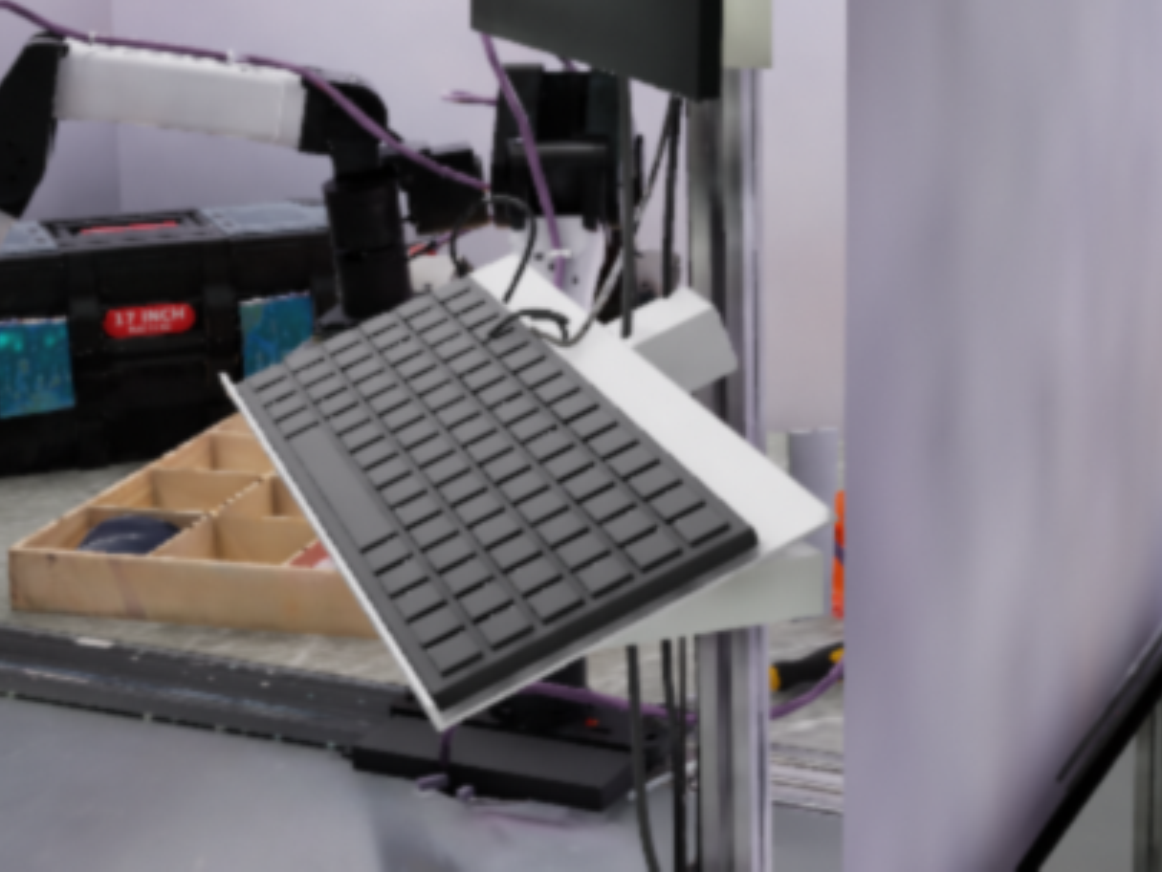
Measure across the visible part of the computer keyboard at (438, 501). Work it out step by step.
Physical size ~ 14.3 cm
Edges: (344, 561), (606, 396)
Apparent size = sqrt((606 - 344)**2 + (561 - 396)**2) = 310 px
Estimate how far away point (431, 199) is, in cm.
190.7
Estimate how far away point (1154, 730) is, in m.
2.256
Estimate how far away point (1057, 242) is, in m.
1.675
